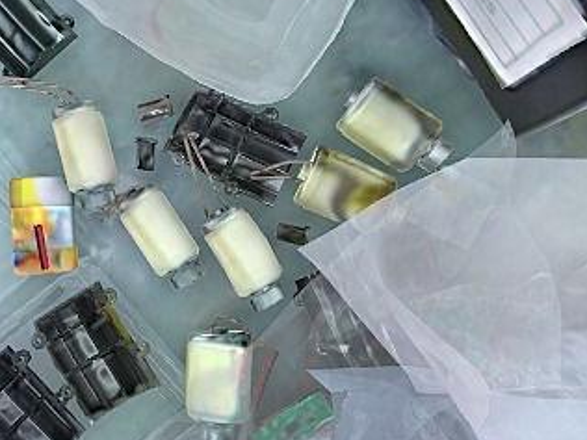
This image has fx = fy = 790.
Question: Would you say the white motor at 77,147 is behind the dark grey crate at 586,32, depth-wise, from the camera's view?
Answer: Yes.

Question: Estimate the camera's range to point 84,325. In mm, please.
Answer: 251 millimeters.

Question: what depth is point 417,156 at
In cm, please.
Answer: 25.2 centimeters.

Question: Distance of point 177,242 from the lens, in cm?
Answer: 23.9 centimeters.

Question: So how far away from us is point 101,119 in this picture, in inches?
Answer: 9.7 inches.

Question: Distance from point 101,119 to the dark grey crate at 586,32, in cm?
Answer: 13.9 centimeters.

